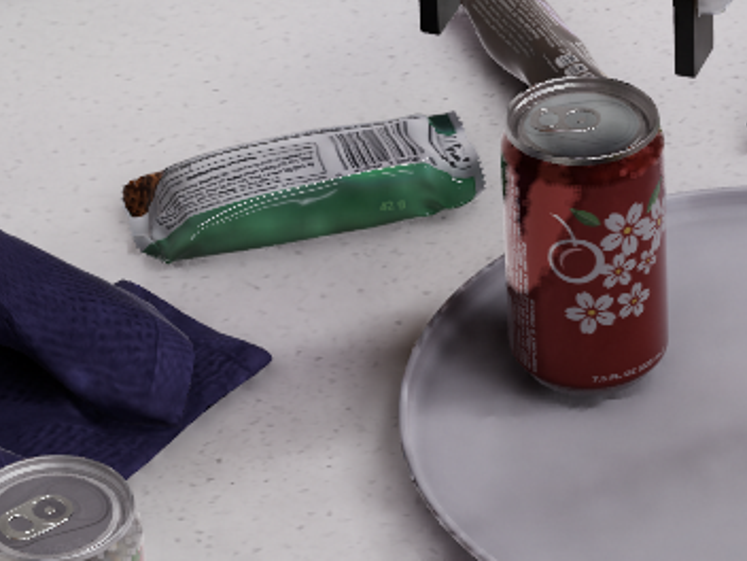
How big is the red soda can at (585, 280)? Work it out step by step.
True size ≈ 11.3 cm
Endpoints: (581, 76), (588, 395)
Size in pixels = √((588 − 581)² + (395 − 76)²) = 319 px
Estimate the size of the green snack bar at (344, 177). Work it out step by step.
True size ≈ 13.7 cm
Endpoints: (127, 217), (477, 154)
Size in pixels = √((477 − 127)² + (217 − 154)²) = 356 px
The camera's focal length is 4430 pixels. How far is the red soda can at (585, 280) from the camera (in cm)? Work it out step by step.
Depth = focal length × true size ÷ size in pixels = 4430 × 11.3 ÷ 319 = 156.9 cm
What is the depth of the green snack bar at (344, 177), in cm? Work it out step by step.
Depth = focal length × true size ÷ size in pixels = 4430 × 13.7 ÷ 356 = 170.5 cm
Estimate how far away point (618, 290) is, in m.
1.56
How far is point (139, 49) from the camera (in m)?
1.82
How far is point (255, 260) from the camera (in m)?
1.69
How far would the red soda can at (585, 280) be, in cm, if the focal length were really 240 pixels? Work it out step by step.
Depth = focal length × true size ÷ size in pixels = 240 × 11.3 ÷ 319 = 8.5 cm
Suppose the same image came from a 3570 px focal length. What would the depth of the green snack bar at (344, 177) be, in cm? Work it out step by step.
Depth = focal length × true size ÷ size in pixels = 3570 × 13.7 ÷ 356 = 137.4 cm
